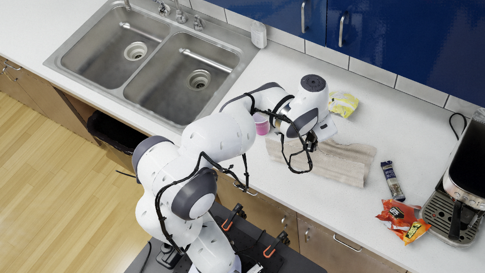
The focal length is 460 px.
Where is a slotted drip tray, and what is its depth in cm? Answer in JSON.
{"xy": [462, 233], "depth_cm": 147.5}
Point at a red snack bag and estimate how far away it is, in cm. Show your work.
Position in the image: (399, 216)
Endpoints: (381, 211), (417, 220)
Size in the image = sqrt((417 - 381)^2 + (220 - 211)^2) = 37 px
Actual size: about 11.4 cm
Depth = focal length * actual size / size in the image = 460 * 11.4 / 37 = 141.7 cm
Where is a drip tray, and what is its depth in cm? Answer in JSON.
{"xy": [459, 245], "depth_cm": 145.9}
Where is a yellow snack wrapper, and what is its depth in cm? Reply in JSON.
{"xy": [344, 108], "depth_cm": 172.9}
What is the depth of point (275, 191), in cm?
165.3
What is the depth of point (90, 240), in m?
2.51
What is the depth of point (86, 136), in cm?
271.5
